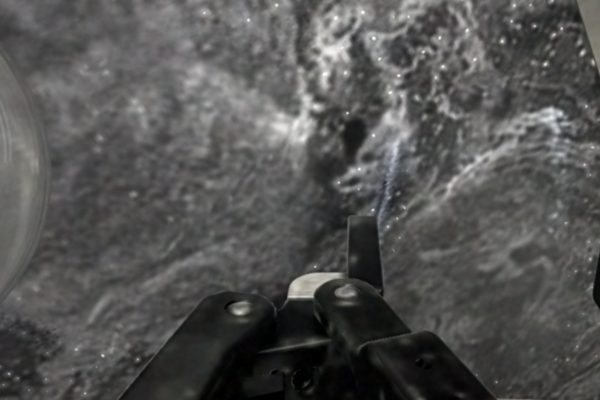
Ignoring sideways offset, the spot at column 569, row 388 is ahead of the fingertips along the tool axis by 12.0 cm.
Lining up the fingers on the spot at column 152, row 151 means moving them 10.7 cm left and 0.3 cm up.
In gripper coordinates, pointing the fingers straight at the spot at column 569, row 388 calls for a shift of 7.2 cm right and 13.3 cm down.
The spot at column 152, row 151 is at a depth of 24.0 cm.
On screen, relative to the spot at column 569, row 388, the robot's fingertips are higher.
